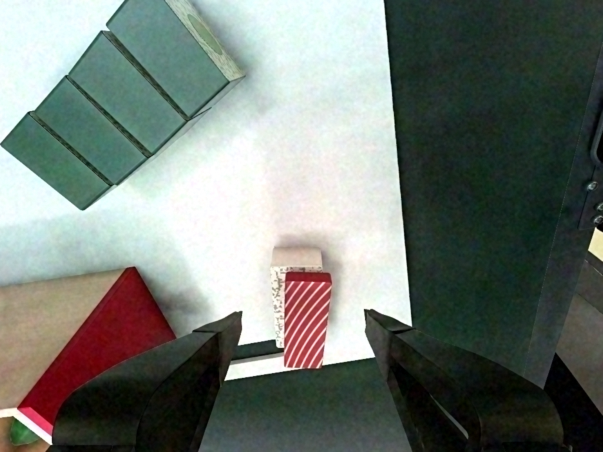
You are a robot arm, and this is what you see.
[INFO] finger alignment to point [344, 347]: 1 inch right / 3 inches down.
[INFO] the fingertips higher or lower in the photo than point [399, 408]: Higher.
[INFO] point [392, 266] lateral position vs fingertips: 2 inches right.
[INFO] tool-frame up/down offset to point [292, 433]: Shift 9 inches down.
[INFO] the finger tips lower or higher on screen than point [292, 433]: Higher.
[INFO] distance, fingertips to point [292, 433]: 10 inches.
